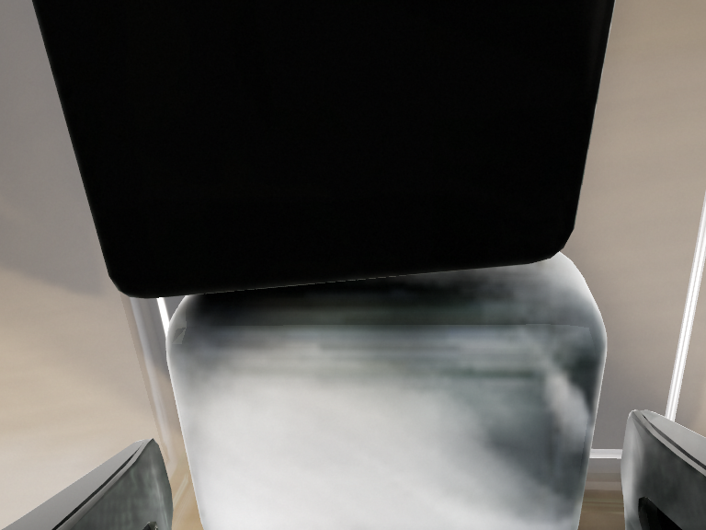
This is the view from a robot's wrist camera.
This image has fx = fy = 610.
> How much distance separates the camera from the spot at pixel column 349, row 68? (Unit: meters)
0.064
> Is the spot at pixel column 417, row 241 in excess of 0.1 m from the lens?
No
> Estimate the camera's range to the spot at pixel column 230, row 372. (Unit: meters)
0.084
> Which of the spot at pixel column 546, row 456 and the spot at pixel column 387, row 61 is at the front, depth-wise?
spot at pixel column 387, row 61
> What distance separates the spot at pixel column 248, row 338 from the spot at pixel column 417, row 241? (Unit: meters)
0.028
> What's the depth of the spot at pixel column 248, row 338 in this frame? (Unit: meters)
0.083
> distance the spot at pixel column 230, row 372 and the spot at pixel column 349, row 68
(Unit: meters)
0.044
